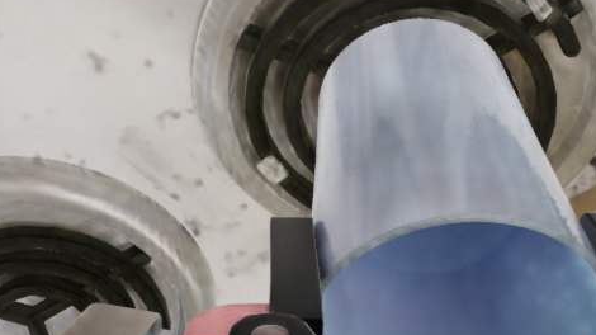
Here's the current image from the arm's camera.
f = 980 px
What is the depth value of the spot at (x=471, y=179)? (in cm)
Answer: ~14.5 centimeters
Depth-wise, which is further back, the spot at (x=509, y=245) or the spot at (x=207, y=306)?
Answer: the spot at (x=207, y=306)
Which one is farther, camera-wise: the spot at (x=272, y=57) or the spot at (x=97, y=264)?
Answer: the spot at (x=97, y=264)
Would you say the spot at (x=427, y=105) sits under 32 centimeters away from the camera?
Answer: yes
Tell me the distance between the spot at (x=207, y=306) and the spot at (x=509, y=245). (in cm)
Answer: ~19.3 centimeters
What is the depth value of the spot at (x=388, y=263)? (in cm)
Answer: ~19.3 centimeters
How far are the spot at (x=97, y=264) and the spot at (x=272, y=57) from each other? (in cm)
Answer: ~11.4 centimeters
Let me check the distance from the spot at (x=427, y=105) to the spot at (x=471, y=179). (in cm)
Answer: ~2.3 centimeters
